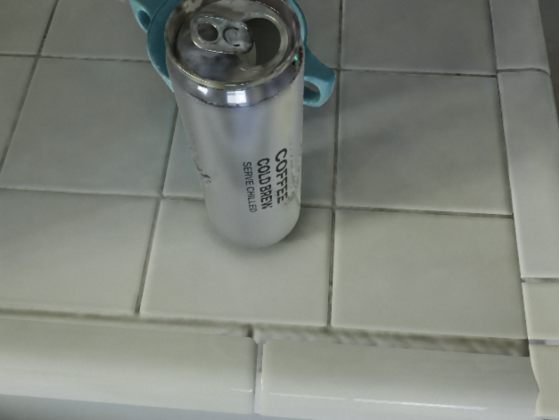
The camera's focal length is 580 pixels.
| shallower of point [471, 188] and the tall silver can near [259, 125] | The tall silver can near [259, 125] |
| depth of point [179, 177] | 14.9 in |
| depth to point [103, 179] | 14.9 in |
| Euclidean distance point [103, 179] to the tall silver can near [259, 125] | 7.0 in |
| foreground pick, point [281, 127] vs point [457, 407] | Point [281, 127] |
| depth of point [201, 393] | 12.7 in |
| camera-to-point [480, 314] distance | 13.1 in |
